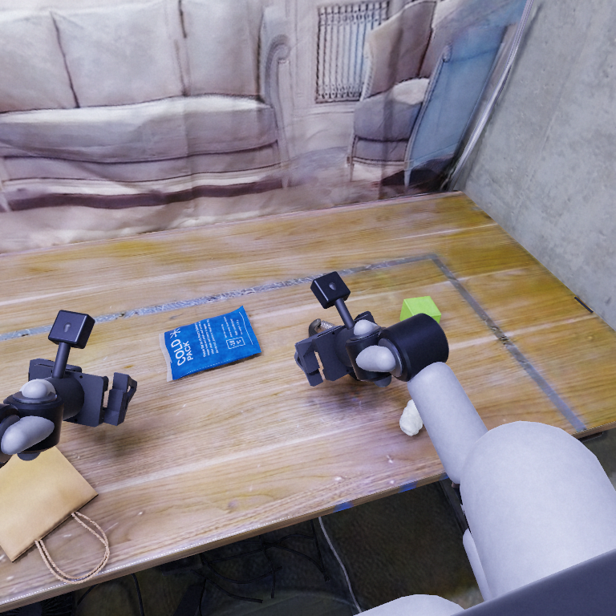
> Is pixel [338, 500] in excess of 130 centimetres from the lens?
no
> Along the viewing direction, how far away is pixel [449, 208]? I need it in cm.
about 127.6 centimetres
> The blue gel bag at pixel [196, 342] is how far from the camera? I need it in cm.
about 87.3 centimetres
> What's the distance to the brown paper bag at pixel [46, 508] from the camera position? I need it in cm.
about 65.9 centimetres
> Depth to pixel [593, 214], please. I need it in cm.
about 96.7 centimetres
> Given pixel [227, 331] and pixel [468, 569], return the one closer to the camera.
pixel [227, 331]
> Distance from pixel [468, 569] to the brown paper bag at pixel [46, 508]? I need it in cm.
about 124.5 centimetres
